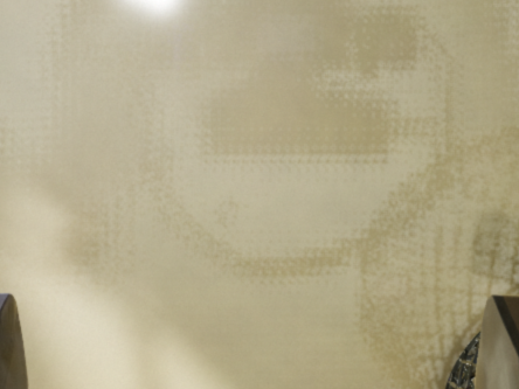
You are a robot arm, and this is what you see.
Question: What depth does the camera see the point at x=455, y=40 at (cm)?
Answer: 24.9

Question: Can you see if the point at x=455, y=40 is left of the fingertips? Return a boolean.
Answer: false

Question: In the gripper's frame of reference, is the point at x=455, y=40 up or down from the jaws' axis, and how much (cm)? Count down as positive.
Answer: -3.1

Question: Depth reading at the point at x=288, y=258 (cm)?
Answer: 28.0

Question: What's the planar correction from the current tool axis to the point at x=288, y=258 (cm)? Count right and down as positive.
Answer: (0.8, 4.5)

